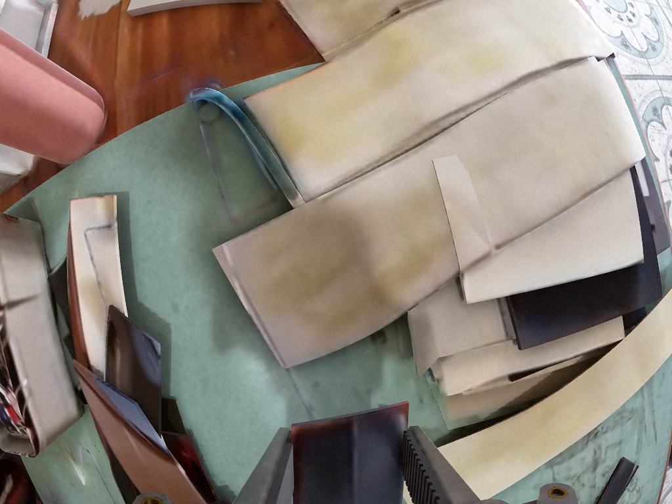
Tell me which way, left or right, the TCP should go for the brown leather strip at 117,411.
=> left
Does aligning the hand with the cream leather strip at 562,422 involve moving right?
=> Yes
If I want the fingers aimed exactly at the cream strip at 355,267, how do I shift them without going forward, in cm? Leave out the unit. Use signs: + is right and up.
=> [0.4, 8.1]
Estimate how much forward motion is left before the fingertips draw level with the brown leather strip at 117,411. In cm, please. Leave out the unit.
=> 4.2
